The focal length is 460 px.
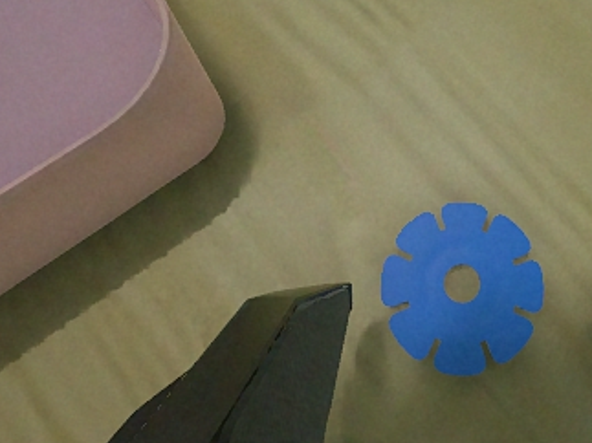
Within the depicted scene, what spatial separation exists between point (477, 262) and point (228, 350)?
76mm

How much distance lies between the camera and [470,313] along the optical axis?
0.377ft

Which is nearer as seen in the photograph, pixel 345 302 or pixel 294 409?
pixel 294 409

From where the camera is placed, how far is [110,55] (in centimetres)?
16.4

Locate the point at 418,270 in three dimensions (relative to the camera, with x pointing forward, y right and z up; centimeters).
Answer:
(12.1, 3.3, -1.2)

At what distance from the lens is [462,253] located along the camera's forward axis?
118 mm

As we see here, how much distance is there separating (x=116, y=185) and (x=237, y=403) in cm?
9.1

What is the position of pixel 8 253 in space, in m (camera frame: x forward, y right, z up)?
(0.136, -0.059, -0.003)

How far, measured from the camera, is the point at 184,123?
12.6 centimetres

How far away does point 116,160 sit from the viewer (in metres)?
0.121

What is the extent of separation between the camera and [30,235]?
0.436 ft

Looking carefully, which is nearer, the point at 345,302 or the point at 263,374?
the point at 263,374

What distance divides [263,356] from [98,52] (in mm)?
139

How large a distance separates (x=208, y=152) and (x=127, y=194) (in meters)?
0.022

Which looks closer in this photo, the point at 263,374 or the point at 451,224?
the point at 263,374

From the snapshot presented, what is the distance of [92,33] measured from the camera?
0.551 feet

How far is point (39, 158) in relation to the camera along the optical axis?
16.2cm
